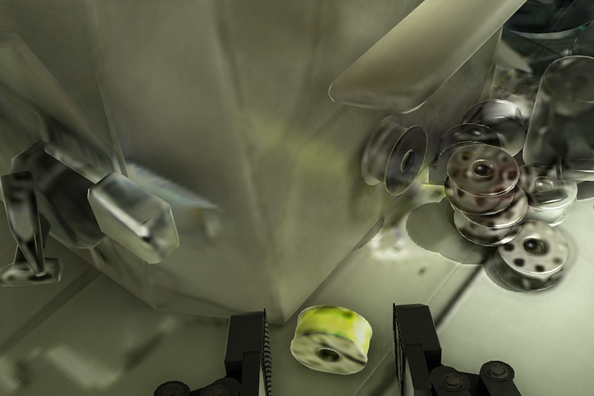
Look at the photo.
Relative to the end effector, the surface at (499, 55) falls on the right.
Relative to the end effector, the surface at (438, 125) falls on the right.
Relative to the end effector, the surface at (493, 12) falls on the right.
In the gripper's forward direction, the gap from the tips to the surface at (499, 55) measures 13 centimeters.
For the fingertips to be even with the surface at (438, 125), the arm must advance 8 centimeters.
